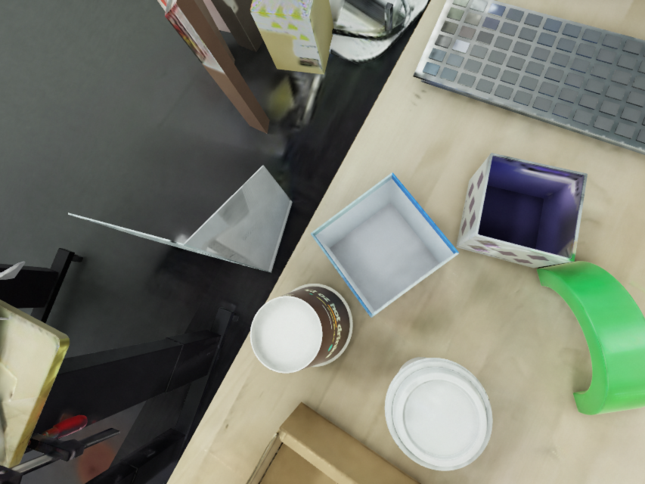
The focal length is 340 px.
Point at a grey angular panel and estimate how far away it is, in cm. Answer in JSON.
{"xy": [230, 235], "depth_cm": 97.3}
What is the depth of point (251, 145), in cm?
140.8
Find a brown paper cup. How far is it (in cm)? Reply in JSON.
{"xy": [297, 345], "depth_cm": 28.6}
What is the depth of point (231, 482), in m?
0.371
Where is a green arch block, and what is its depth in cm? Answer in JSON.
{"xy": [624, 352], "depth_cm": 27.5}
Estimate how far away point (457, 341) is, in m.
0.361
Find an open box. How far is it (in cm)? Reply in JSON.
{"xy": [494, 211], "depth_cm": 37.4}
